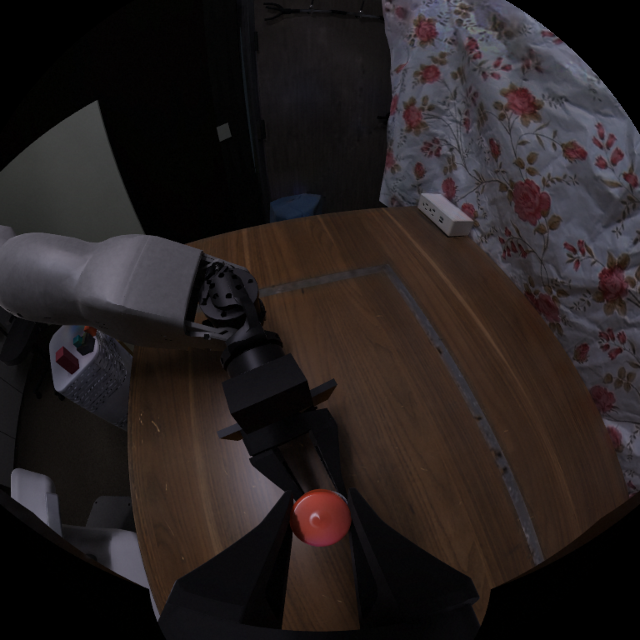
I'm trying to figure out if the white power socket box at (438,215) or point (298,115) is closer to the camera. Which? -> The white power socket box at (438,215).
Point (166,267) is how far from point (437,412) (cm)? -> 34.3 cm.
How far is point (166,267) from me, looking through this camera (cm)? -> 20.5 cm.
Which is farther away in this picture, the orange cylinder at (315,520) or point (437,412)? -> Point (437,412).
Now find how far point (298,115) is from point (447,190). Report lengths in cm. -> 130.2 cm.
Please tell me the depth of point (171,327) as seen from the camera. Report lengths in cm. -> 19.6 cm.
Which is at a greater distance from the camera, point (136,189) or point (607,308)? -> Point (136,189).
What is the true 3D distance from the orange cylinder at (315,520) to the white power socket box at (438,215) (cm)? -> 61.7 cm.
